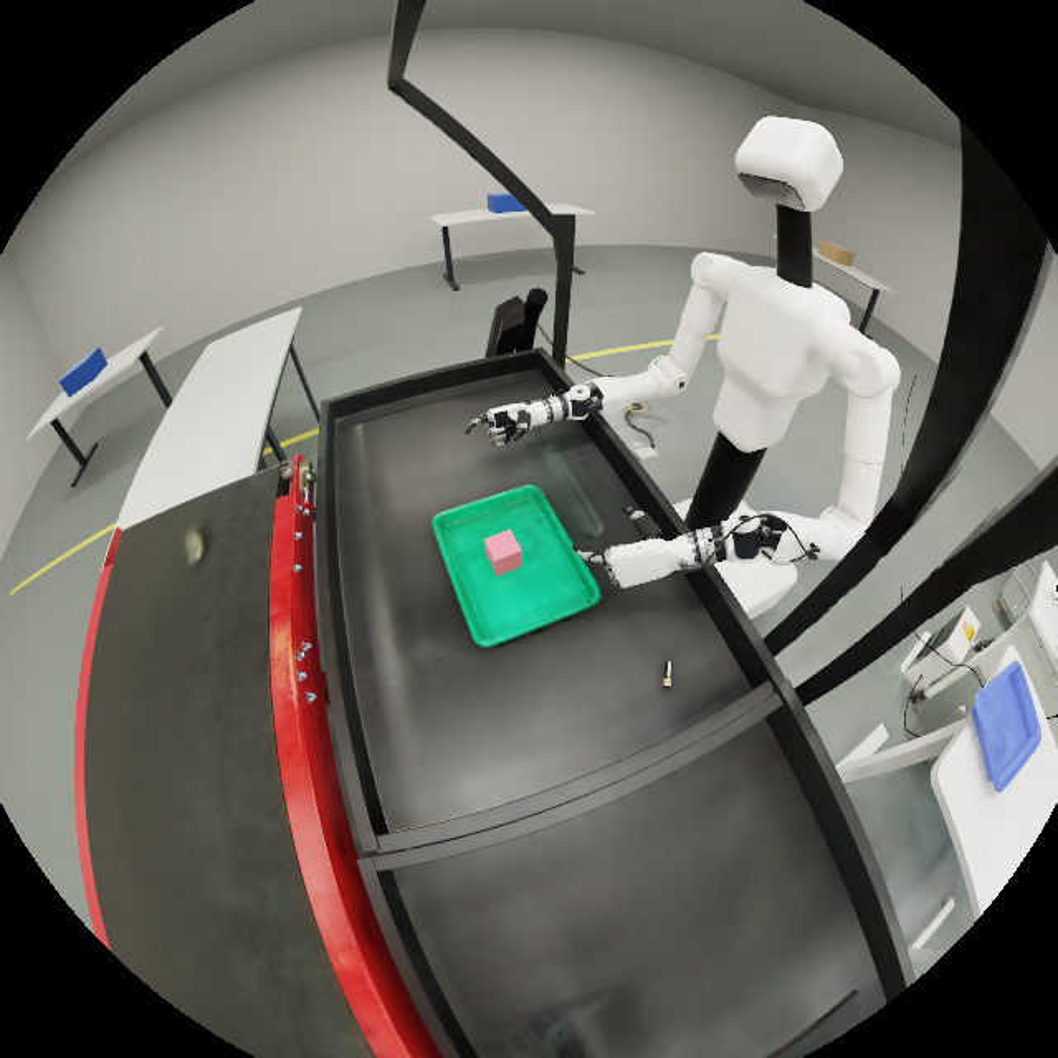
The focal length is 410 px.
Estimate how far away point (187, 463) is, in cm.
114.5
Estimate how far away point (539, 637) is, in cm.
75.6
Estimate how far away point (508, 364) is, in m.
1.29
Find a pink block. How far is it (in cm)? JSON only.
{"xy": [506, 554], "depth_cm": 79.8}
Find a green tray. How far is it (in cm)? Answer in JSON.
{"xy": [557, 571], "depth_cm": 84.2}
